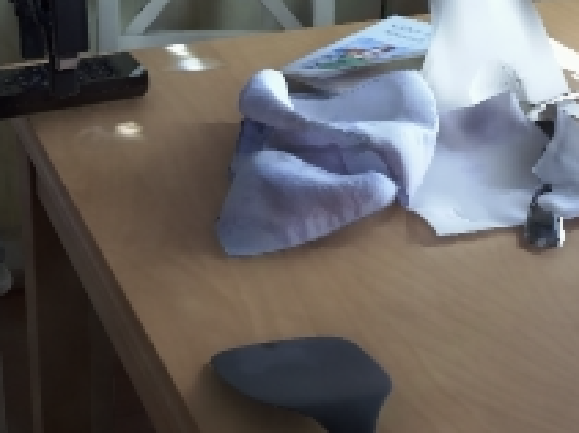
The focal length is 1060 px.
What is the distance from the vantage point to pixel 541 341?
66.9cm

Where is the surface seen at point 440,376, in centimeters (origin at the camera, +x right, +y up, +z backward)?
(8.6, -9.3, -63.1)

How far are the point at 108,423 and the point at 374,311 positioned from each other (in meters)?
0.869

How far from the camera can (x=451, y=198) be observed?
2.662ft

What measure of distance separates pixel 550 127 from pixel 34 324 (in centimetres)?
54.2

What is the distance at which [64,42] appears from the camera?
802 millimetres

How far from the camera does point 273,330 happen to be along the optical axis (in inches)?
25.85

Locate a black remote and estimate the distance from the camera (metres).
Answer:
(105, 80), 0.895 metres

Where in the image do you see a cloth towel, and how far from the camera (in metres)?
[391,141], 0.771 metres

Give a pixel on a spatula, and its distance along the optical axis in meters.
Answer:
(347, 379), 0.578 meters

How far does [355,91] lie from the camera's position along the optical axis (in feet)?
2.894

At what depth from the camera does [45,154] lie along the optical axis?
835 mm

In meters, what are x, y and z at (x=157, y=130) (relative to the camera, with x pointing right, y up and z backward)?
(-0.110, 0.072, -0.879)

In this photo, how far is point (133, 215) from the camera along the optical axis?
76.0cm

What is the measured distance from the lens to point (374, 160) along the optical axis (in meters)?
0.771

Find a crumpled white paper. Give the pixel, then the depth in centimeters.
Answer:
(476,64), 93.1 centimeters

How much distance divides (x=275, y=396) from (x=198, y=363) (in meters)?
0.080
